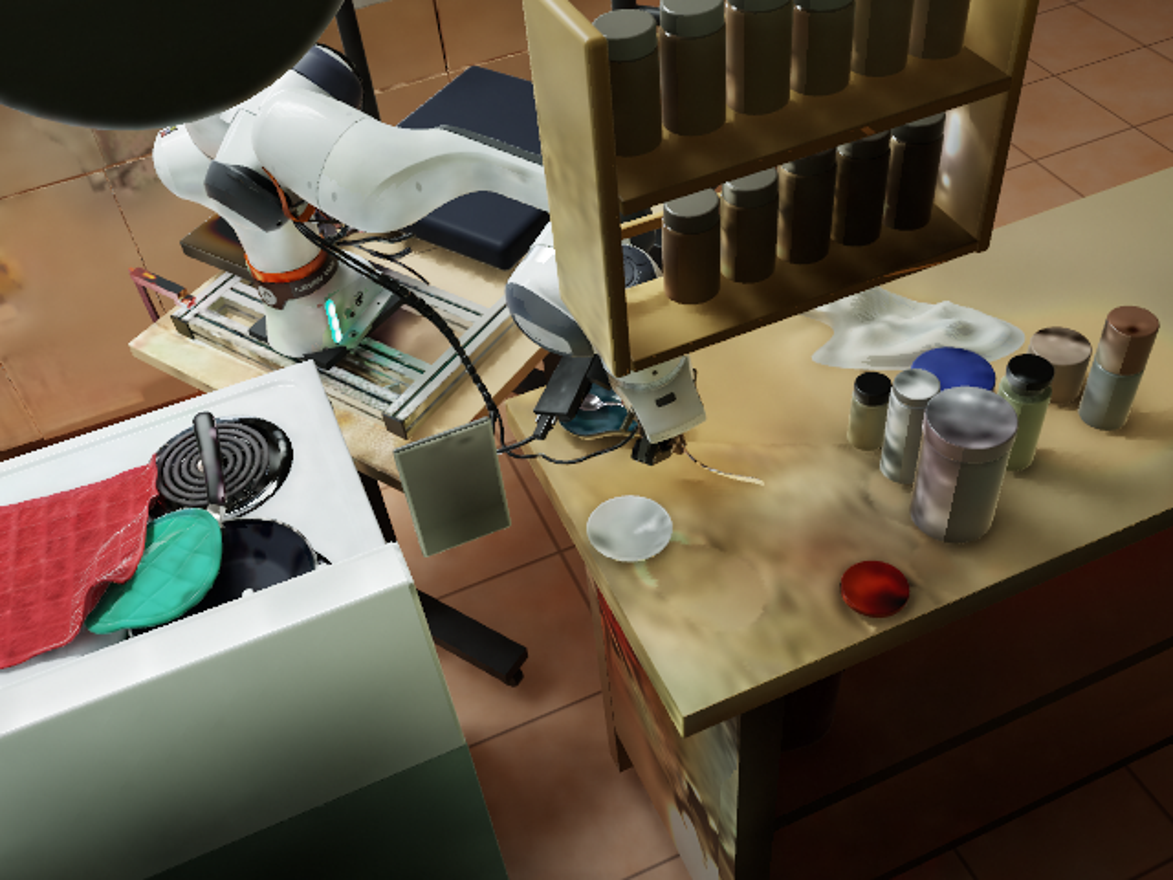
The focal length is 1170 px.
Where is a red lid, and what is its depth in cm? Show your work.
Position in the image: (884, 589)
Endpoints: (839, 589), (910, 589)
Size in the image = 910 - 839 = 71 px
Real size ≈ 7.6 cm
Depth = focal length · real size / size in the image = 1170 · 7.6 / 71 = 125.2 cm
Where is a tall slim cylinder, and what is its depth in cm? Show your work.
Position in the image: (1107, 378)
Endpoints: (1097, 428), (1138, 306)
Size in the image = √((1138 - 1097)² + (428 - 306)²) = 129 px
Real size ≈ 15.7 cm
Depth = focal length · real size / size in the image = 1170 · 15.7 / 129 = 142.4 cm
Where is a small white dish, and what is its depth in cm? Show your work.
Position in the image: (647, 523)
Endpoints: (586, 528), (672, 528)
Size in the image = 672 - 586 = 86 px
Real size ≈ 9.8 cm
Depth = focal length · real size / size in the image = 1170 · 9.8 / 86 = 133.3 cm
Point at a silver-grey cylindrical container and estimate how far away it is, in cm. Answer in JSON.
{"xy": [968, 450], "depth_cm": 119.5}
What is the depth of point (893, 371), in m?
1.506
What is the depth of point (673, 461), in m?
1.426
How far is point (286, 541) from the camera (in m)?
1.342
